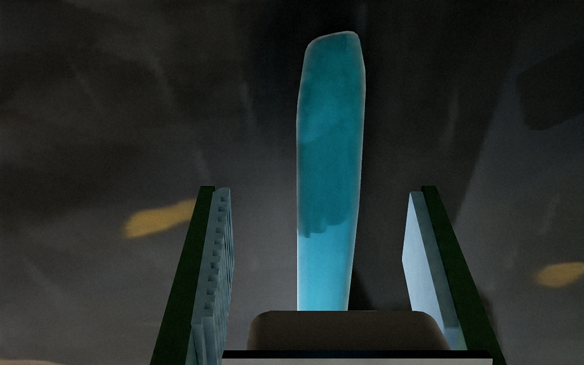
Counting only the direction the gripper points, the surface at (42, 213) is ahead of the jaw tips by 3 cm.
The along-axis distance from the fingertips to the surface at (20, 244) works out to 4 cm.
To center on the surface at (582, 60), the arm must translate right.
With the gripper as reference, the surface at (20, 244) sits to the left.
